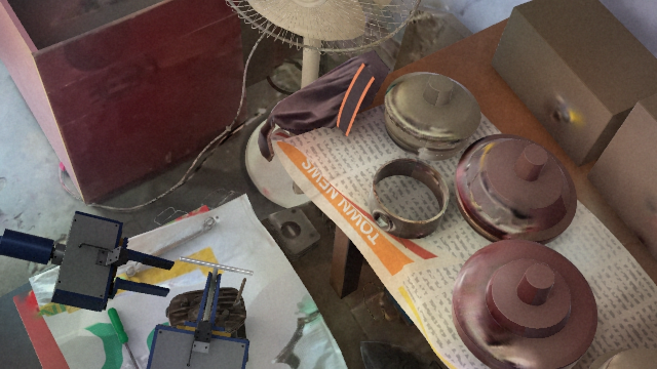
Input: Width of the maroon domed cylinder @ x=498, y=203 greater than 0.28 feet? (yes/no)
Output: yes
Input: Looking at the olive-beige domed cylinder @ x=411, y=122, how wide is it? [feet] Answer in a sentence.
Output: The olive-beige domed cylinder @ x=411, y=122 is roughly 0.5 feet across.
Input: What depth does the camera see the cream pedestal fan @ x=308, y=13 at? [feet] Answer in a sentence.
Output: The distance from the camera to the cream pedestal fan @ x=308, y=13 comes out to 5.5 feet.
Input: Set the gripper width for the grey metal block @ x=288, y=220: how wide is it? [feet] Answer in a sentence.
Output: In reality, the grey metal block @ x=288, y=220 is 0.3 feet wide.
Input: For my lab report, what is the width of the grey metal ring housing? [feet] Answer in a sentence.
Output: The grey metal ring housing measures 0.4 feet across.
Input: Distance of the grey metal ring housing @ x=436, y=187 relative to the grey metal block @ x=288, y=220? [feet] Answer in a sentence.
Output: A straight line from the grey metal block @ x=288, y=220 to the grey metal ring housing @ x=436, y=187 would be 2.3 feet long.
